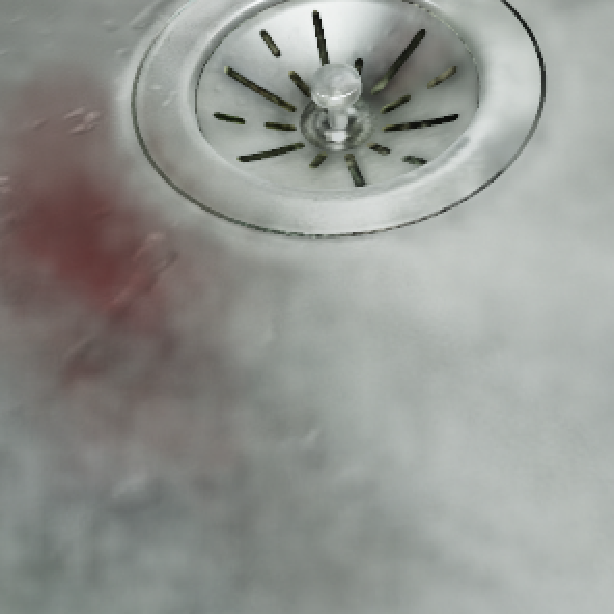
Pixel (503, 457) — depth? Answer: It's 11.9cm away.
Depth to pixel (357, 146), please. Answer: Estimated at 18.8cm.
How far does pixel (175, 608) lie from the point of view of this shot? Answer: Approximately 11.3cm.
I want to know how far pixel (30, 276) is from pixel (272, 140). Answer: I'd say 7.9cm.
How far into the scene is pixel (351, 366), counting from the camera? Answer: Depth: 13.1cm.
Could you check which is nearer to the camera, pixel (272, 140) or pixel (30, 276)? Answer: Looks like pixel (30, 276).
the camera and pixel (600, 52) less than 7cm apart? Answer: nope
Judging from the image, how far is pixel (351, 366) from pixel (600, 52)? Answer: Looks like 11.4cm.
